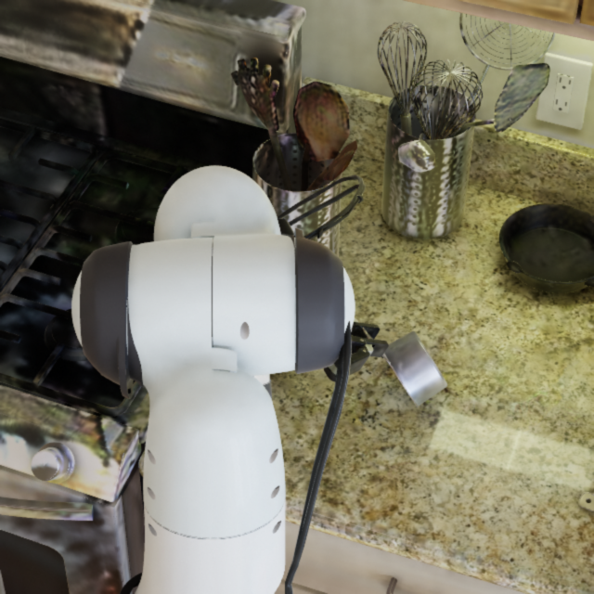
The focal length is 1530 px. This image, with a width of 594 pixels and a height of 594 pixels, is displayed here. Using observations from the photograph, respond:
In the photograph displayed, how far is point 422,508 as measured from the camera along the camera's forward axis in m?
1.805

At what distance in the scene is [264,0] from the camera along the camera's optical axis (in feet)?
6.653

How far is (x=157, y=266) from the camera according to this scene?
1.163 meters

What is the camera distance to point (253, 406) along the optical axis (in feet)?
3.704

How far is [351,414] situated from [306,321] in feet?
2.489

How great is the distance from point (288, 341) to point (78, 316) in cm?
16.2

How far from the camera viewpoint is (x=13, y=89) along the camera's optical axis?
2.255m

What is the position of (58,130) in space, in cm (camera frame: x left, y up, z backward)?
(35.1, 24.5, -225.3)

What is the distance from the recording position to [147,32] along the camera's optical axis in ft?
6.742

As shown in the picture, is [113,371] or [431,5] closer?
[113,371]

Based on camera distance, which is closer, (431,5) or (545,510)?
(431,5)

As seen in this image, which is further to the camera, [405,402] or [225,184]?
[405,402]

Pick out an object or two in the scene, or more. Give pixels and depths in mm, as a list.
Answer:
- black frying pan [527,238]: 2118 mm
- silver utensil [424,161]: 1900 mm
- cast iron stove grates [64,257]: 2044 mm
- large wooden spoon [320,122]: 1954 mm
- turner [522,96]: 1946 mm
- whisk [449,71]: 1924 mm

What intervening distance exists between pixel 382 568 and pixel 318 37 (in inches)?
29.51

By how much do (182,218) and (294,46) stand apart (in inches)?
32.43

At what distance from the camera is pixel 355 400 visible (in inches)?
75.55

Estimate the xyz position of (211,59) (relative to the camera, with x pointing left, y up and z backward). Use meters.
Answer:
(0.114, 0.316, -2.042)

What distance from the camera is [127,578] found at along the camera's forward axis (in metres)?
1.988
